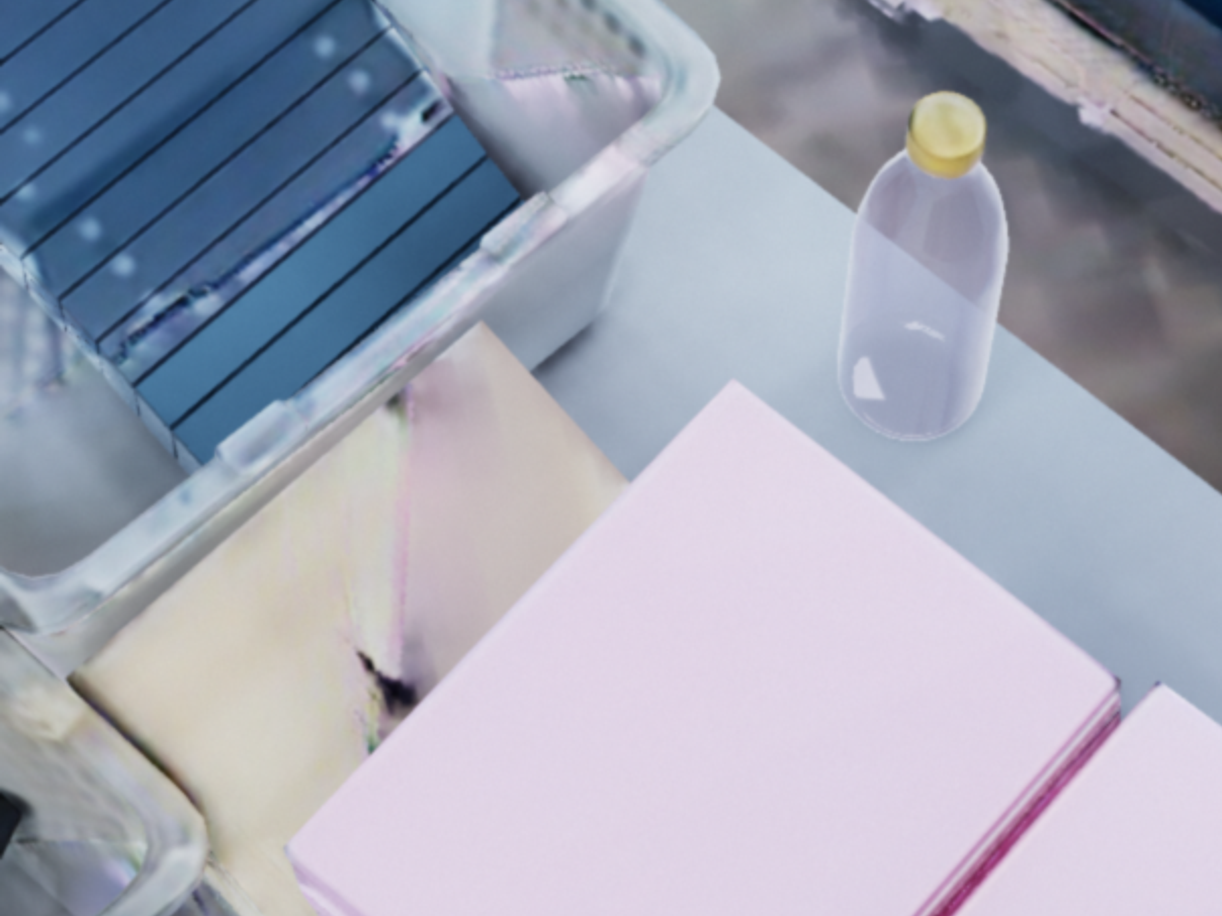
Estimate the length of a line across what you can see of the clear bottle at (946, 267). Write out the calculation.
Physical size: about 6.1 cm
Opposite edges: (850, 256), (1003, 275)
Size in pixels = sqrt((1003 - 850)^2 + (275 - 256)^2) = 154 px
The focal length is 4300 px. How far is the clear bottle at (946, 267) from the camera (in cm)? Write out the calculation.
Distance = focal length * physical size / size in pixels = 4300 * 6.1 / 154 = 170.3 cm
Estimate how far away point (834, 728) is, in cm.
131.1
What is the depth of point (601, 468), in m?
1.60
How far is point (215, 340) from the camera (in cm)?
173.1
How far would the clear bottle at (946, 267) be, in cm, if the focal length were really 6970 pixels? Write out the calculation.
Distance = focal length * physical size / size in pixels = 6970 * 6.1 / 154 = 276.1 cm
